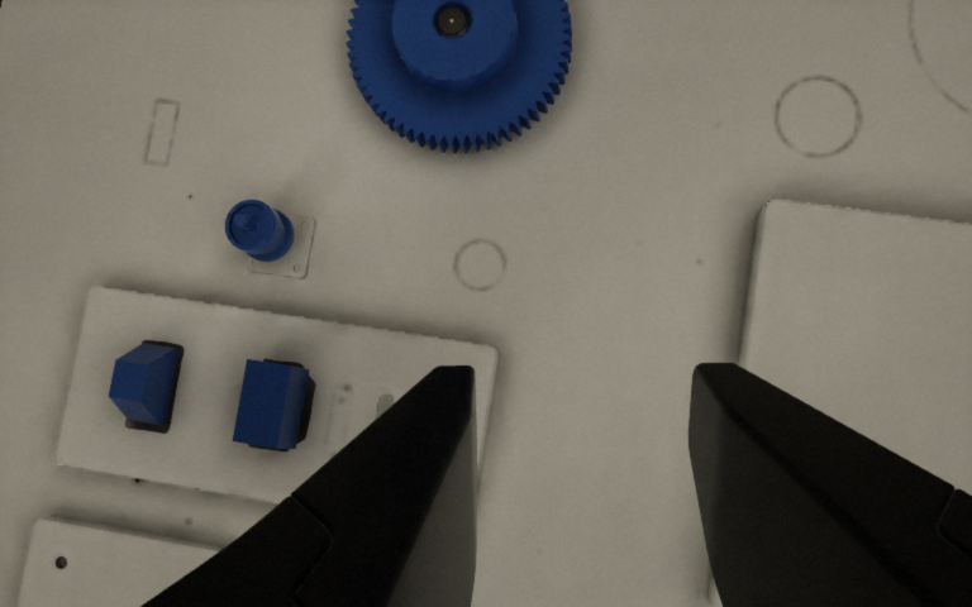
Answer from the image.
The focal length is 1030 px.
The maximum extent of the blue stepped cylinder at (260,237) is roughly 0.019 m.
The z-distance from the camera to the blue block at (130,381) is 0.267 m.
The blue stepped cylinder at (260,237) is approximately 0.014 m in width.
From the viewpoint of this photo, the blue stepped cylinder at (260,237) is 0.268 m away.
